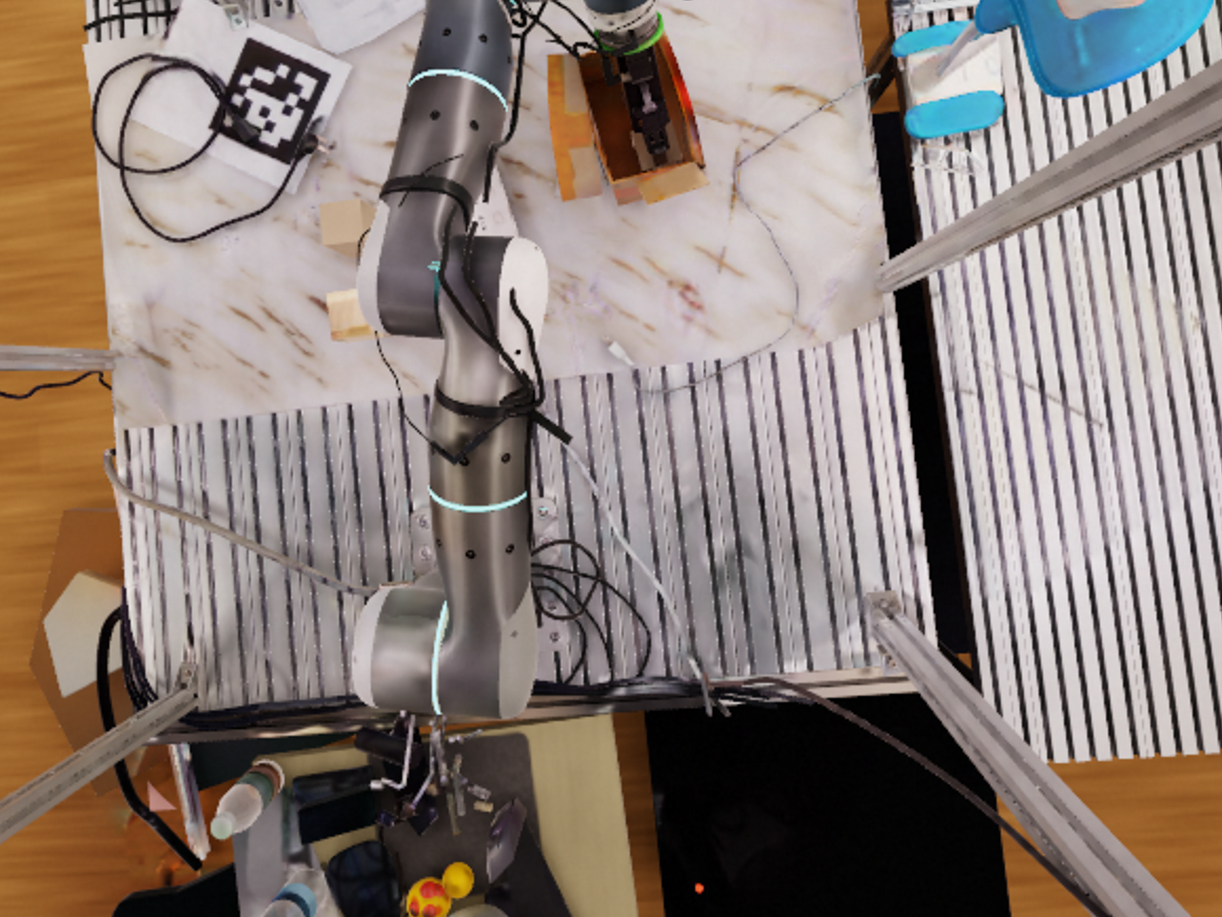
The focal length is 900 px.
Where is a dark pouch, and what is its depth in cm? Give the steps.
Location: (363, 886)
Edge pixels: (337, 904), (397, 884)
Apparent span = sqrt((397 - 337)**2 + (904 - 884)**2) = 63 px
Physical span ~ 9.8 cm
Distance = focal length * physical span / apparent span = 900 * 9.8 / 63 = 140.0 cm
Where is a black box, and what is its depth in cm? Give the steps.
Location: (314, 825)
Edge pixels: (299, 825), (381, 801)
Apparent span = sqrt((381 - 299)**2 + (825 - 801)**2) = 85 px
Physical span ~ 12.3 cm
Distance = focal length * physical span / apparent span = 900 * 12.3 / 85 = 130.2 cm
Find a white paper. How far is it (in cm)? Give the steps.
Location: (308, 93)
Edge pixels: (210, 155), (268, 27)
Apparent span = sqrt((268 - 210)**2 + (155 - 27)**2) = 141 px
Physical span ~ 22.0 cm
Distance = focal length * physical span / apparent span = 900 * 22.0 / 141 = 140.4 cm
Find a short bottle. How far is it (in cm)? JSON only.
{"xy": [234, 806], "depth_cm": 125.1}
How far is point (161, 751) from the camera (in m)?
2.07
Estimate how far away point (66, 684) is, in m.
1.98
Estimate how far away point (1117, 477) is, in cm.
131.9
